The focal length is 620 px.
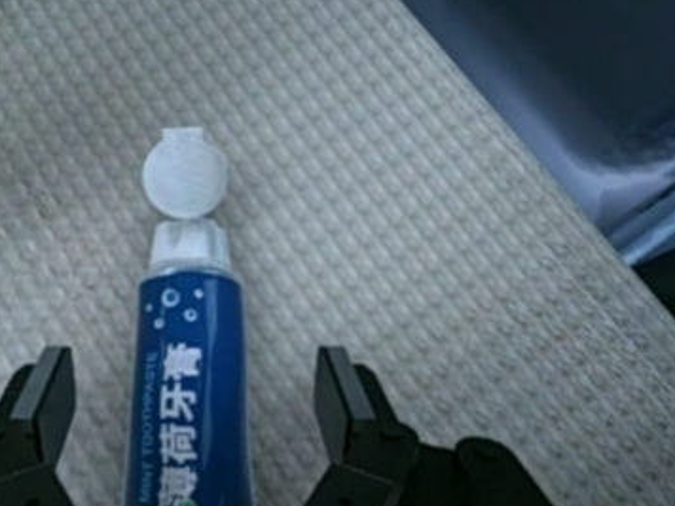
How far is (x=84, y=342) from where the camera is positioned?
22.6 centimetres

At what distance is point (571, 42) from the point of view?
0.496 metres

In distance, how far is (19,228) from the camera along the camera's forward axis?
0.235m

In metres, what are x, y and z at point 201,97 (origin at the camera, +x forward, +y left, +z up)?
(0.272, 0.061, 0.068)

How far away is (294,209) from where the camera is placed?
0.264 metres

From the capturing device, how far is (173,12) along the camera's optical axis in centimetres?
28.4

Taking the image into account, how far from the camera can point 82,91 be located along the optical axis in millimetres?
261

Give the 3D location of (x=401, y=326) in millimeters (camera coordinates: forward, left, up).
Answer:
(257, -22, -30)

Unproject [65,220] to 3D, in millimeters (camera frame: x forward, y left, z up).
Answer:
(240, 112, 14)

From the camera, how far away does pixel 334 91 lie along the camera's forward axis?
11.29 inches

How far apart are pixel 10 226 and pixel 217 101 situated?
4.09 inches

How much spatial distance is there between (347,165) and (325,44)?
0.061 meters

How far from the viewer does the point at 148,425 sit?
0.616ft

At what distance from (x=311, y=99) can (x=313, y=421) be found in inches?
5.49

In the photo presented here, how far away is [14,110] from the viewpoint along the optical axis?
25.1cm

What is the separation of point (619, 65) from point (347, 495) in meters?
0.441
